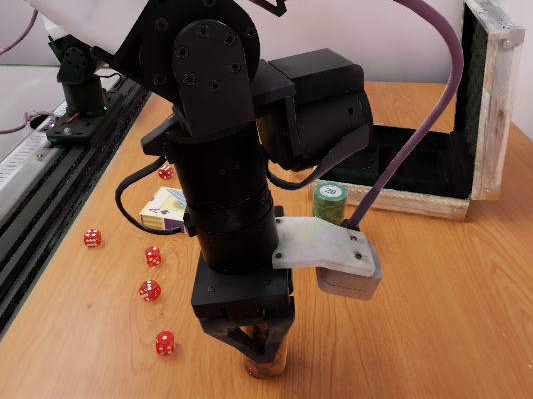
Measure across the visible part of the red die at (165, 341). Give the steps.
True size ≈ 2.2 cm
Edge pixels: (165, 331), (165, 356)
Apparent size = 356 − 331 = 25 px
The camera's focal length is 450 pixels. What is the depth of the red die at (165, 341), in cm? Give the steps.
Depth = focal length × true size / apparent size = 450 × 2.2 / 25 = 39.6 cm
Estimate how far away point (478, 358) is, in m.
0.413
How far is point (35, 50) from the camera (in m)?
1.042
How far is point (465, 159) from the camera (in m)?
0.642
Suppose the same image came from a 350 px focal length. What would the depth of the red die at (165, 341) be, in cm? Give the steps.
Depth = focal length × true size / apparent size = 350 × 2.2 / 25 = 30.8 cm
